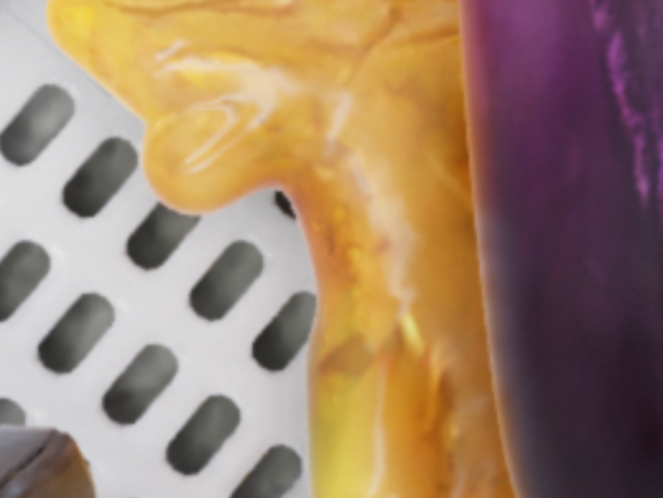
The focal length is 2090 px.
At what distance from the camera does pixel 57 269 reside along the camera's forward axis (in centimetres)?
24.9

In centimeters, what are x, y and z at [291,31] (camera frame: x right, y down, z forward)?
(-0.4, -2.3, 22.6)

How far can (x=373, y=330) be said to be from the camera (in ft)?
0.753

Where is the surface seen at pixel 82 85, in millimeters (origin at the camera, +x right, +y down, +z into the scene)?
(-29, -19, 250)

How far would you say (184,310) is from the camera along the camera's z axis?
0.820 ft

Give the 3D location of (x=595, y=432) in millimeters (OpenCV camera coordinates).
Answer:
(24, 17, 192)

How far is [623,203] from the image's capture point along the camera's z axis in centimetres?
19.0

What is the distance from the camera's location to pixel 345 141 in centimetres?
22.8

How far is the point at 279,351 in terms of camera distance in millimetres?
258

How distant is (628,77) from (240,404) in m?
0.078

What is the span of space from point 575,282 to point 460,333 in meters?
0.038

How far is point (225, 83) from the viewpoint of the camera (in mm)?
226

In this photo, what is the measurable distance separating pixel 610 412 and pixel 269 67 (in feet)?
0.193

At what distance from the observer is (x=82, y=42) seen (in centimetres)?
22.9

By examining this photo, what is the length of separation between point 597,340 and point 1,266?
9.1 centimetres

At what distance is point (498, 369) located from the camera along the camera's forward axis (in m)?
0.205
